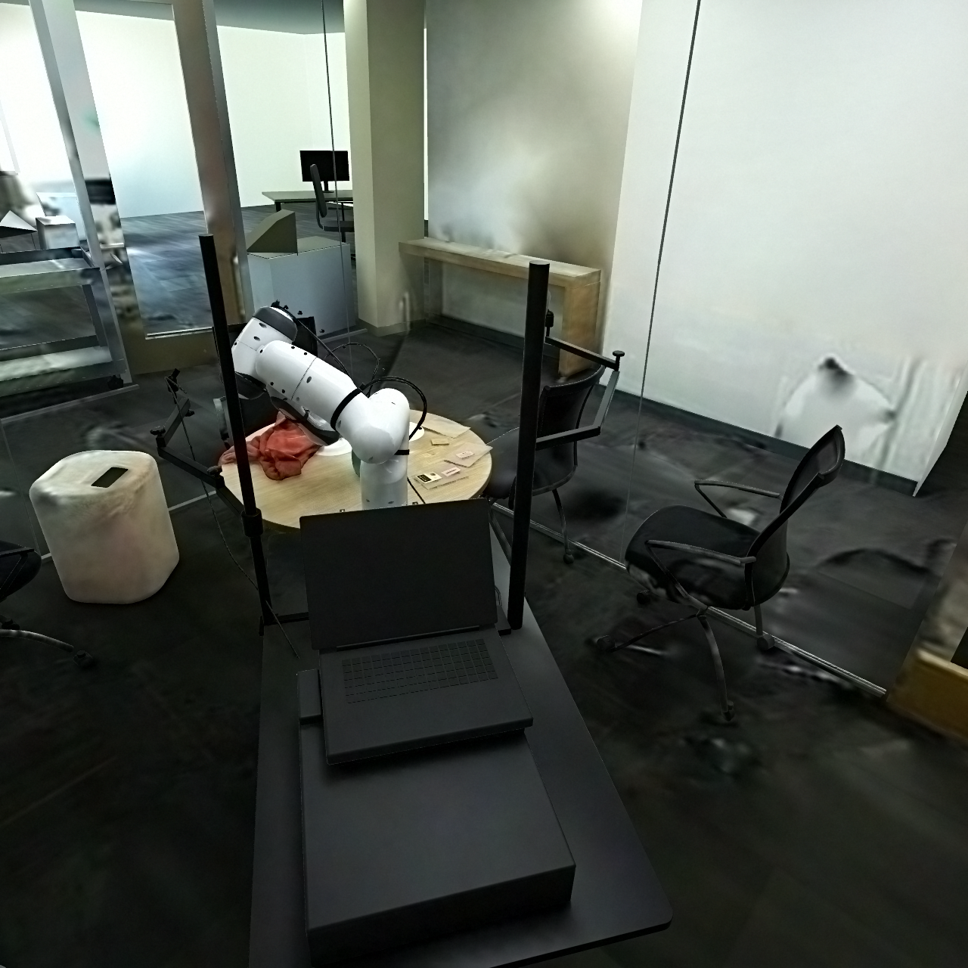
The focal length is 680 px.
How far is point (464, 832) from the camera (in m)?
1.002
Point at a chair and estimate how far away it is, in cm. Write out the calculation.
Location: (728, 576)
Edges: (645, 521), (787, 574)
Span in the image = sqrt((787 - 645)^2 + (574 - 521)^2) = 152 px
Real span: about 51.7 cm
Distance from the camera = focal length * real span / span in the image = 680 * 51.7 / 152 = 231.3 cm
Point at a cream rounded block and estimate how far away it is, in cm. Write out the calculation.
Location: (113, 522)
Edges: (86, 451), (123, 603)
Span in the image = sqrt((123 - 86)^2 + (603 - 451)^2) = 156 px
Real span: about 63.5 cm
Distance from the camera = focal length * real span / span in the image = 680 * 63.5 / 156 = 276.8 cm
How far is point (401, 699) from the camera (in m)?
1.162
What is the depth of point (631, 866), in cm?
105.8
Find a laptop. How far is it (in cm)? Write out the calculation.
Location: (420, 634)
Edges: (399, 505), (431, 748)
Span in the image = sqrt((431 - 399)^2 + (748 - 505)^2) = 245 px
Real span: about 43.5 cm
Distance from the camera = focal length * real span / span in the image = 680 * 43.5 / 245 = 120.7 cm
